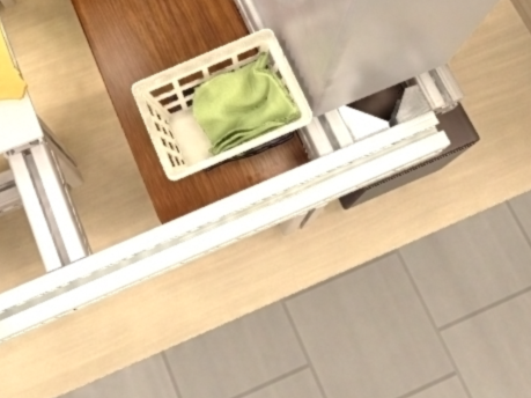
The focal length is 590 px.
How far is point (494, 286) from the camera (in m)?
1.396
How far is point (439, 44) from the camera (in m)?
0.513
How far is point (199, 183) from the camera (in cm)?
59.3
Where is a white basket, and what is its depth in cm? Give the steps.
Pixel: (179, 123)
Edges: (149, 134), (293, 73)
Apparent size = sqrt((293 - 149)^2 + (134 - 73)^2) = 156 px
Actual size: about 14.6 cm
Depth = focal length * actual size / apparent size = 590 * 14.6 / 156 = 55.2 cm
